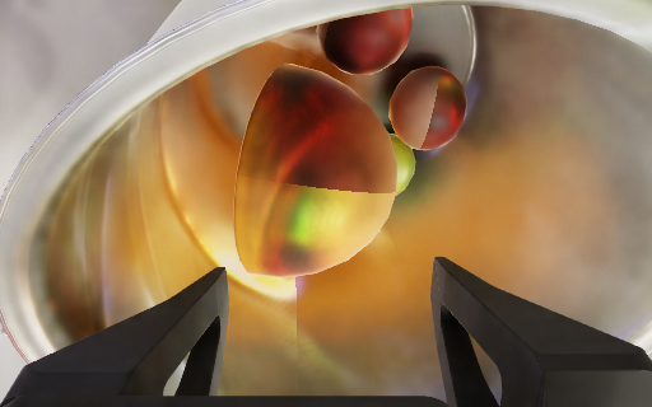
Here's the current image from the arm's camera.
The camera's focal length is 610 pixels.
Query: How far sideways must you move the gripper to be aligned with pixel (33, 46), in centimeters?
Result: Just about 9.8 centimeters left.
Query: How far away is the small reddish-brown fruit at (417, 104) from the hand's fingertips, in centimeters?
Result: Close to 7.1 centimeters.
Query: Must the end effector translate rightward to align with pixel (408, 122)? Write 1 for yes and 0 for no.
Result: 1
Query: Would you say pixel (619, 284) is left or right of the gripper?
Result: Right, judging by the image.
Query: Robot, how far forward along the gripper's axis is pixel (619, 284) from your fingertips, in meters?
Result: It's 0.007 meters.
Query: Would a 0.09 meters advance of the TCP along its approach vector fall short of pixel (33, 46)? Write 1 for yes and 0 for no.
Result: 0
